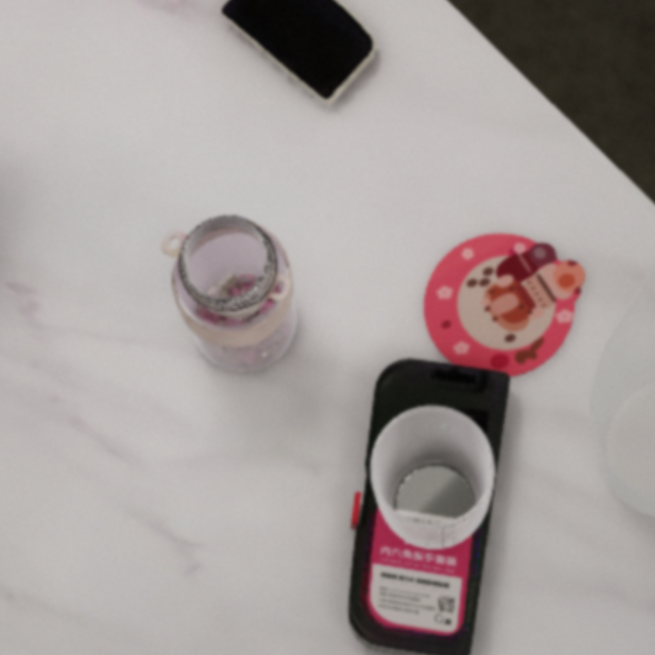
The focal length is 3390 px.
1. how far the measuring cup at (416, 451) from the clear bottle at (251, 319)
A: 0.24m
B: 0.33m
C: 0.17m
C: 0.17m
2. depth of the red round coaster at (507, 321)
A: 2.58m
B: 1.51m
A: 2.58m
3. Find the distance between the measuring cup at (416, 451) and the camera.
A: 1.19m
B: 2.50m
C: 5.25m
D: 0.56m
B: 2.50m
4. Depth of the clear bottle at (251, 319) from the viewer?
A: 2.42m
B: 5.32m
A: 2.42m
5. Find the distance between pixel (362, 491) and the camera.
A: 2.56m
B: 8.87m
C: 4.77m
A: 2.56m
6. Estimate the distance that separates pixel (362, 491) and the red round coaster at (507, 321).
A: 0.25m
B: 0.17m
B: 0.17m
